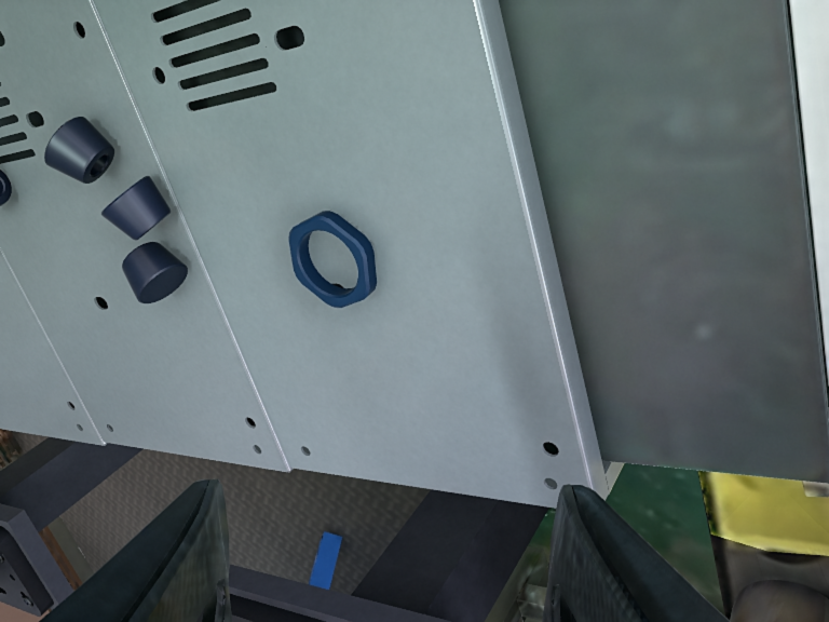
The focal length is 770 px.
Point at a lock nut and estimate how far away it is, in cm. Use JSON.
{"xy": [336, 300], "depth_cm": 21.2}
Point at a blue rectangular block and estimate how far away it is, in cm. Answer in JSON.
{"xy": [329, 545], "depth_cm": 170.3}
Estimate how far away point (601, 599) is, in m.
0.075
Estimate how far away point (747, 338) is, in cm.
17.1
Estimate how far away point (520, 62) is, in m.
0.167
